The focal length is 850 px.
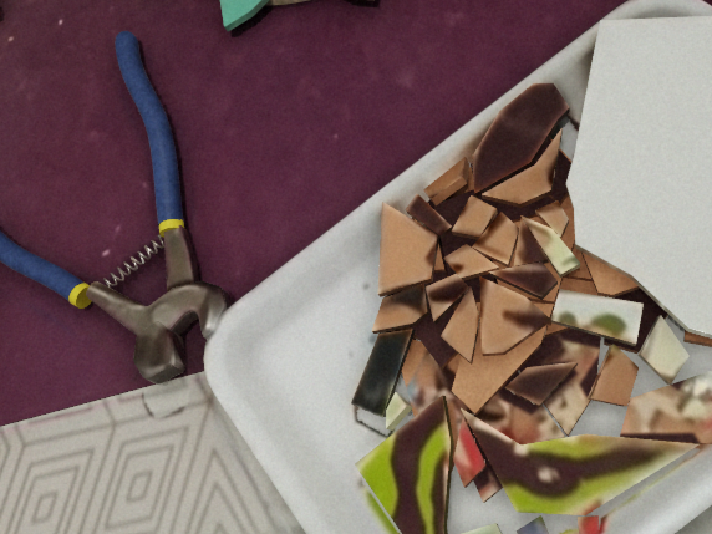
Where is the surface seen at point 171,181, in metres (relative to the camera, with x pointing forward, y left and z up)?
(0.449, 0.096, 0.045)

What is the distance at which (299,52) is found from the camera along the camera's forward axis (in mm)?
473

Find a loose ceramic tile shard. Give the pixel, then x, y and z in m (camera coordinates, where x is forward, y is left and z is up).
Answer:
(529, 488), at (0.354, -0.073, -0.093)

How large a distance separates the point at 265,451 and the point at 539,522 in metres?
0.124

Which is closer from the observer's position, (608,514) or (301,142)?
(608,514)

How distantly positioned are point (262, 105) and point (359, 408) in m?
0.178

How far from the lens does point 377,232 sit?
0.412 metres

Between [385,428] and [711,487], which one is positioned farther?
[385,428]

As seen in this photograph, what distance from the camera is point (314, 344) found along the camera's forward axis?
0.408 metres

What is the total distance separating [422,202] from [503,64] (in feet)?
0.304

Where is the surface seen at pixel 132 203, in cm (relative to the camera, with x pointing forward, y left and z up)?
(46.8, 12.1, 3.4)

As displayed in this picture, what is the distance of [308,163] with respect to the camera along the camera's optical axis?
0.448 metres

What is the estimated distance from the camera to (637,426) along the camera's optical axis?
0.354m

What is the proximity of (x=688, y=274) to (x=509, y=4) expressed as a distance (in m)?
0.178

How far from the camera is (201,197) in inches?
18.02

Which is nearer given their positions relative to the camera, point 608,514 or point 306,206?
point 608,514

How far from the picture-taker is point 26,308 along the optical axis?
462 millimetres

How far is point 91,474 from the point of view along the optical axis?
0.421 m
